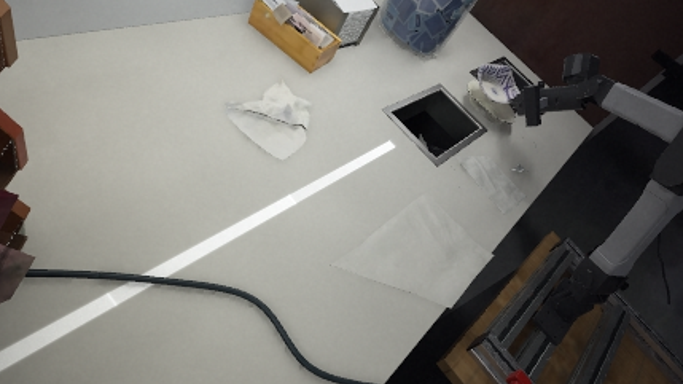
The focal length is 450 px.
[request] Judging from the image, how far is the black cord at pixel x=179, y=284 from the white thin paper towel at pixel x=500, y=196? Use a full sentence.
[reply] The actual distance between the black cord at pixel x=179, y=284 and the white thin paper towel at pixel x=500, y=196 is close to 0.739 m.
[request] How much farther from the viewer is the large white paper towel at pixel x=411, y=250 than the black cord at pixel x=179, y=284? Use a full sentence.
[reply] Compared with the black cord at pixel x=179, y=284, the large white paper towel at pixel x=411, y=250 is farther from the lens by 0.225 m.
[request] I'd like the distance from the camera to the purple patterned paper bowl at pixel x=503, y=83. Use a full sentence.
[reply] The range from the camera to the purple patterned paper bowl at pixel x=503, y=83 is 1.248 m.
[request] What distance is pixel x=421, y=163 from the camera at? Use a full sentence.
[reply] The distance between the lens and pixel x=421, y=163 is 0.970 m.
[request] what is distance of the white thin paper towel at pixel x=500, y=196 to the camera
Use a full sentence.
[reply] The distance from the camera to the white thin paper towel at pixel x=500, y=196 is 1.024 m.
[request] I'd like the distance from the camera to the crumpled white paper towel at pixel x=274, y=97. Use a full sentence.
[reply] Looking through the camera, the crumpled white paper towel at pixel x=274, y=97 is about 0.866 m away.
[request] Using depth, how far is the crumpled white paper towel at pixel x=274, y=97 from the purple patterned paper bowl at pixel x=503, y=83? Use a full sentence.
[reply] The straight-line distance between the crumpled white paper towel at pixel x=274, y=97 and the purple patterned paper bowl at pixel x=503, y=83 is 0.708 m.
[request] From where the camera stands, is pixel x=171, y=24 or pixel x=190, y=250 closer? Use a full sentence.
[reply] Between pixel x=171, y=24 and pixel x=190, y=250, the lens is nearest to pixel x=190, y=250.
